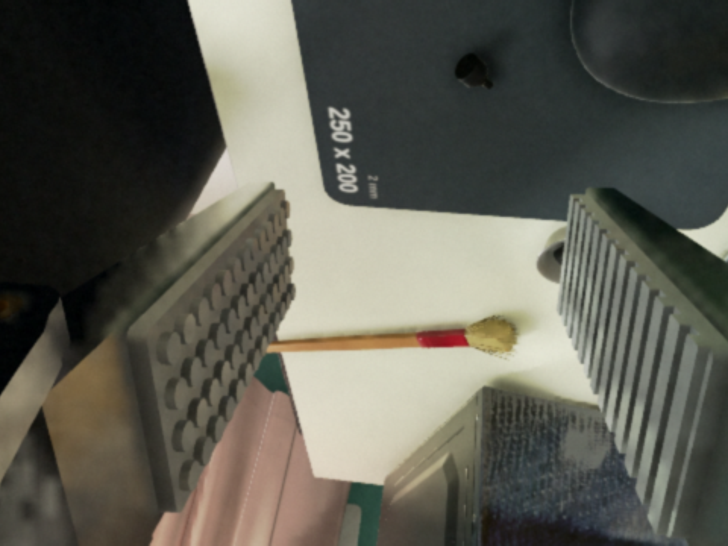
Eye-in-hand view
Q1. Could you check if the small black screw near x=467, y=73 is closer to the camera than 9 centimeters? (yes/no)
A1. no

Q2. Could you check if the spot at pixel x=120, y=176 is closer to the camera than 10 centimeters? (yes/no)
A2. no

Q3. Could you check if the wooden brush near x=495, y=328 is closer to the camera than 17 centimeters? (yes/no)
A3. no

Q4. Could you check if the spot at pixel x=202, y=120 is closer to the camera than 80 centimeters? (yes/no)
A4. yes

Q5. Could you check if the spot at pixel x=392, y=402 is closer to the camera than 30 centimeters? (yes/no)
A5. no

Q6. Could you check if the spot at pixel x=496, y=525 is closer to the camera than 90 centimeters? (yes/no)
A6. yes

